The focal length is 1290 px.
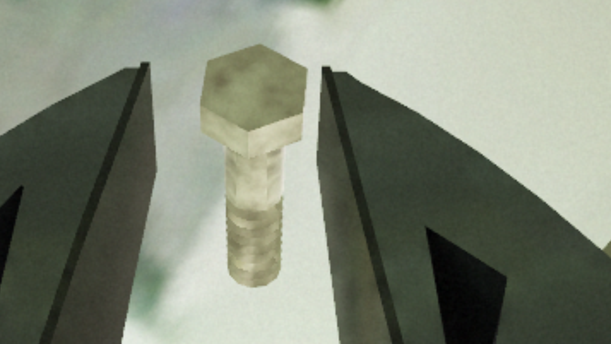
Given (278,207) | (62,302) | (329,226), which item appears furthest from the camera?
(278,207)

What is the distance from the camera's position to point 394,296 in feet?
0.243

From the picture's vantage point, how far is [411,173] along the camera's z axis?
0.276 feet

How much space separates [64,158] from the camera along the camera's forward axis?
0.084 m

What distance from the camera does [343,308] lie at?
0.297ft

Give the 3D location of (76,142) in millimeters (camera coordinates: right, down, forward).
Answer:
(-15, -2, 85)

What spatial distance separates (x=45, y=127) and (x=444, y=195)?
2.7 cm

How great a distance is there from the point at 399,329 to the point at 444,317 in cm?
1.3

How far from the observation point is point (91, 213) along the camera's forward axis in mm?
79

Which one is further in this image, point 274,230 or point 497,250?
point 274,230

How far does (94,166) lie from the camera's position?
83 millimetres

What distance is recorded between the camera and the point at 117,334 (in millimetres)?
91

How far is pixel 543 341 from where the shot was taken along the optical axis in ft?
0.235

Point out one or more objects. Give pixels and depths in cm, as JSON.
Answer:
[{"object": "bolt", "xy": [245, 122], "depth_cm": 10.7}]

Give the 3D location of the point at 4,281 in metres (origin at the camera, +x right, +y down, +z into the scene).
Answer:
(-0.017, 0.006, 0.074)

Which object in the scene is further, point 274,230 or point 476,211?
point 274,230
